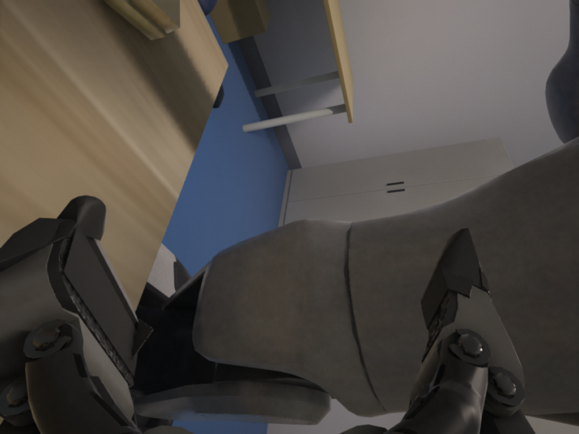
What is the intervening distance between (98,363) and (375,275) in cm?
28.0

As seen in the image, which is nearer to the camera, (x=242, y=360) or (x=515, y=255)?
(x=515, y=255)

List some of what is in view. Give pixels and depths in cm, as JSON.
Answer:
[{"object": "cream notebook", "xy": [147, 25], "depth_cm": 35.6}]

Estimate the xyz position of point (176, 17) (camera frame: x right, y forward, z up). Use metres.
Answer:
(-0.122, 0.366, 0.214)

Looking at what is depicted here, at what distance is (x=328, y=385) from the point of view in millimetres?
334

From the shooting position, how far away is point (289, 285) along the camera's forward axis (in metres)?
0.350

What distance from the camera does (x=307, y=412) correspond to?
1.245 ft

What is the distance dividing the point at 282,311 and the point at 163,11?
32.6 cm

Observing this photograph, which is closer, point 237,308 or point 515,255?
point 515,255

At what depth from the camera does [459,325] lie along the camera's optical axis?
3.57 inches

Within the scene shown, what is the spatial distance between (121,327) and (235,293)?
27.7 centimetres

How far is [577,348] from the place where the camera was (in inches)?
9.65

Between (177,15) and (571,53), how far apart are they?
453 millimetres

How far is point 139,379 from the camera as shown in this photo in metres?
0.668

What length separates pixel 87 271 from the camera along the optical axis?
92 mm

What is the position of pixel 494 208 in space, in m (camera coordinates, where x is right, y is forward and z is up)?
(0.195, 0.324, 0.008)

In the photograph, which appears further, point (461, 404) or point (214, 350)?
point (214, 350)

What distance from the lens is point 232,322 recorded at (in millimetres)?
367
